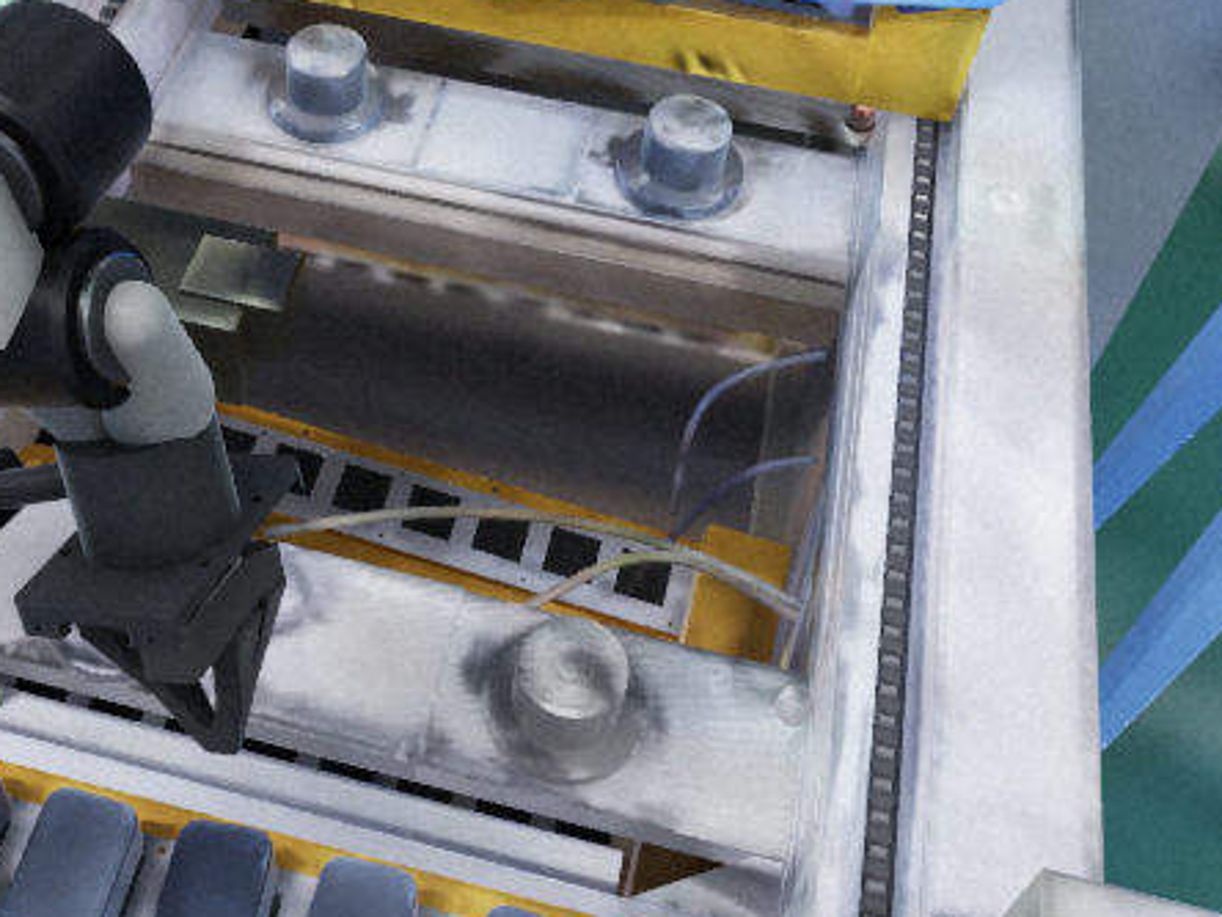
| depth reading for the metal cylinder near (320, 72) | 108 cm |
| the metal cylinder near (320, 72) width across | 8 cm |
